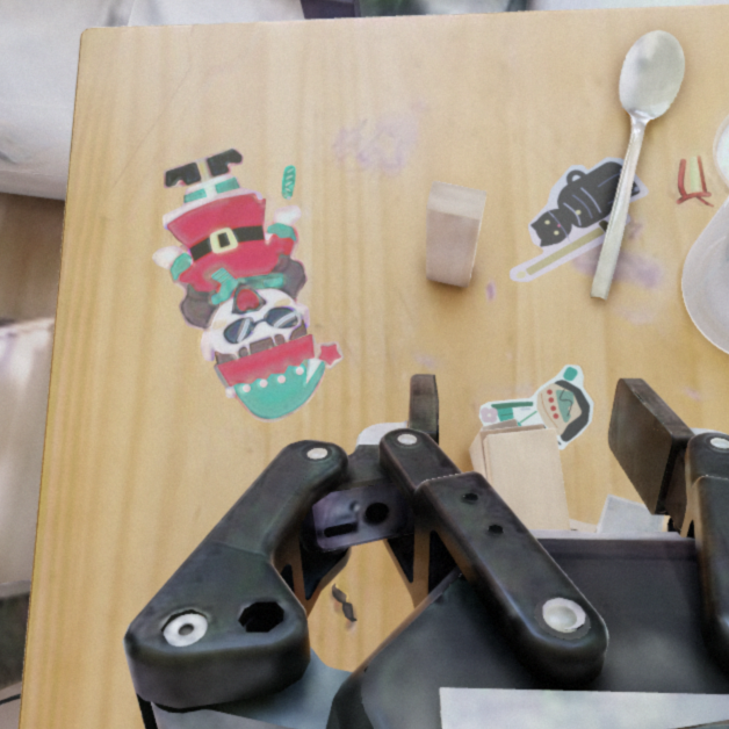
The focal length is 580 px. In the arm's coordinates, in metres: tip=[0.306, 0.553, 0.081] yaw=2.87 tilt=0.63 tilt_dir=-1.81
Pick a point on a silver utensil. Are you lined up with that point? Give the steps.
Silver utensil: pixel (648, 86)
Where the gripper would land if it went straight down: (498, 429)
Error right in the picture: about 0.102 m
Error up in the picture: about 0.220 m
Picture right, in the arm's axes = (cos(yaw), sin(yaw)) = (cos(2.87), sin(2.87)) = (-0.963, 0.268)
Picture up, in the arm's axes = (-sin(yaw), cos(yaw)) = (-0.268, -0.963)
Move = error right * picture right + error up * picture up = 0.102 * (-0.963, 0.268) + 0.220 * (-0.268, -0.963) = (-0.157, -0.185) m
New position = tip + move = (0.306, 0.553) + (-0.157, -0.185) = (0.149, 0.368) m
Length of the move = sqrt((-0.157)^2 + (-0.185)^2) = 0.243 m
Lined up (within 0.02 m)? 0.243 >= 0.02, so no
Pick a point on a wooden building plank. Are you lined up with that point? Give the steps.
Wooden building plank: pixel (450, 244)
Where the gripper would land if it went straight down: (498, 429)
Error right in the picture: about -0.017 m
Error up in the picture: about 0.097 m
Picture right, in the arm's axes = (cos(yaw), sin(yaw)) = (cos(2.87), sin(2.87)) = (-0.963, 0.268)
Picture up, in the arm's axes = (-sin(yaw), cos(yaw)) = (-0.268, -0.963)
Move = error right * picture right + error up * picture up = -0.017 * (-0.963, 0.268) + 0.097 * (-0.268, -0.963) = (-0.010, -0.098) m
New position = tip + move = (0.306, 0.553) + (-0.010, -0.098) = (0.296, 0.455) m
Length of the move = sqrt((-0.010)^2 + (-0.098)^2) = 0.099 m
Lined up (within 0.02 m)? 0.099 >= 0.02, so no
